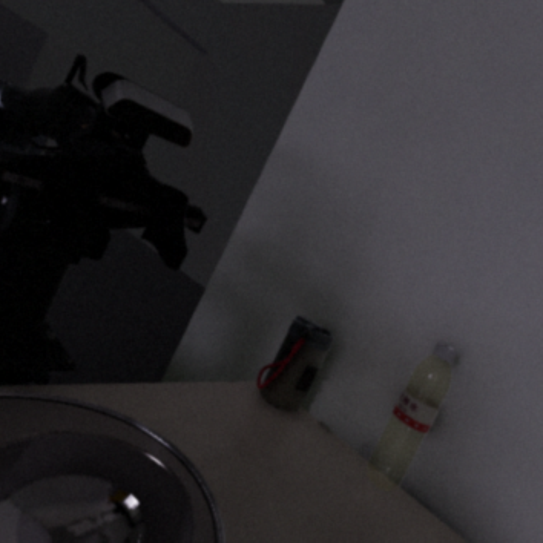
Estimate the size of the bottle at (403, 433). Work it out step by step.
True size ≈ 22.2 cm
Opposite edges: (377, 487), (447, 346)
Size in the image = √((447 − 377)² + (487 − 346)²) = 157 px
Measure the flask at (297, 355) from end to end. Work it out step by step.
True size ≈ 15.1 cm
Opposite edges: (272, 404), (314, 322)
Size in the image = √((314 − 272)² + (404 − 322)²) = 92 px
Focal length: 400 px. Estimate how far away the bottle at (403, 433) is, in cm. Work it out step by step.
Depth = focal length × true size / size in the image = 400 × 22.2 / 157 = 56.6 cm
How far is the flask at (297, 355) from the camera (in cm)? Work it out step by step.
Depth = focal length × true size / size in the image = 400 × 15.1 / 92 = 65.7 cm
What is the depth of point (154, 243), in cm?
35.0
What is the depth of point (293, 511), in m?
0.432
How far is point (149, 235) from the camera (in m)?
0.357
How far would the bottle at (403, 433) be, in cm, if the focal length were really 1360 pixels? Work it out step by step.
Depth = focal length × true size / size in the image = 1360 × 22.2 / 157 = 192.3 cm
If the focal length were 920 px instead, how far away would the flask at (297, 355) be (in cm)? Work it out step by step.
Depth = focal length × true size / size in the image = 920 × 15.1 / 92 = 151.0 cm
